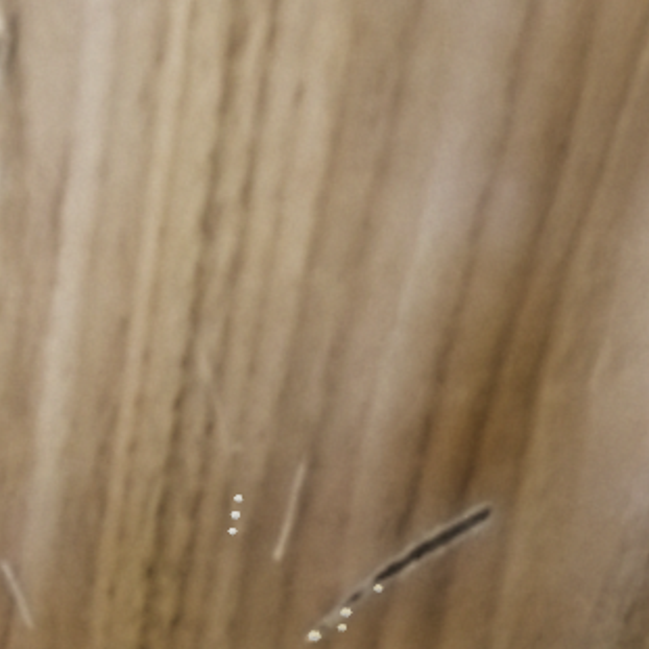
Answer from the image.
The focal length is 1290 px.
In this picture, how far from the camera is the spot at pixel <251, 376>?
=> 19.0 centimetres
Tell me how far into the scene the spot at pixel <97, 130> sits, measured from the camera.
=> 17.3 centimetres
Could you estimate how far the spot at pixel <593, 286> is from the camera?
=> 18.5 centimetres
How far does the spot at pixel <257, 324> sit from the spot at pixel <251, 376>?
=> 0.9 centimetres
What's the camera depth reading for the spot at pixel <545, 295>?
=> 18.6 centimetres
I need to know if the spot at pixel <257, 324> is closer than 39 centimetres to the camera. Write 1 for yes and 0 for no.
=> 1
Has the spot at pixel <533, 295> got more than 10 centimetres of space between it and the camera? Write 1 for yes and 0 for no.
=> 1
